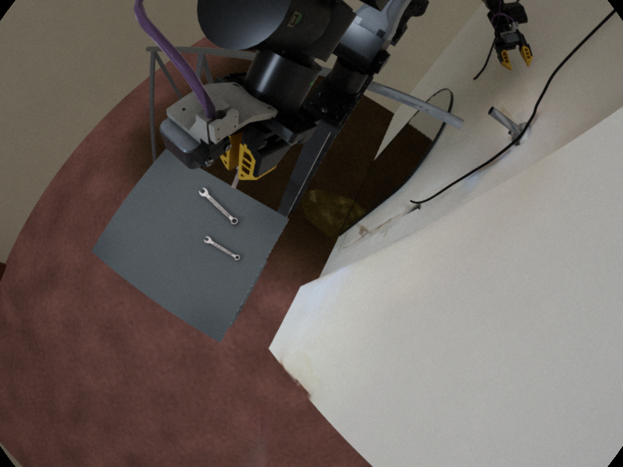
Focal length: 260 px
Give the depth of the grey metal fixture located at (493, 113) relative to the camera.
48.3 cm
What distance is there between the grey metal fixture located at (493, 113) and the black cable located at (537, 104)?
14.0 cm
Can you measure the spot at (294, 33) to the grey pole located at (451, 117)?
64.0 cm
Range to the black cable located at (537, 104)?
42.0 cm
